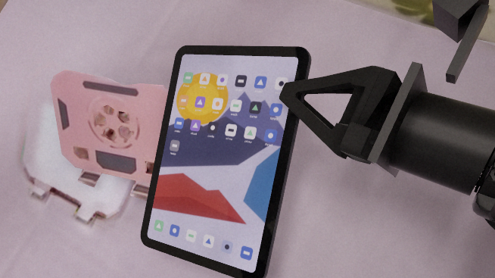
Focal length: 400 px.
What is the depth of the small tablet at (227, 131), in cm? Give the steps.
Real size ≈ 20.2 cm
Edge pixels: (200, 265), (245, 46)
Apparent size = √((245 − 200)² + (265 − 46)²) = 224 px
Distance = focal length × real size ÷ apparent size = 400 × 20.2 ÷ 224 = 36.1 cm
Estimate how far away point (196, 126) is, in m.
0.384
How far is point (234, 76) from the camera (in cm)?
36.7
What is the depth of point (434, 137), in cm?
25.9
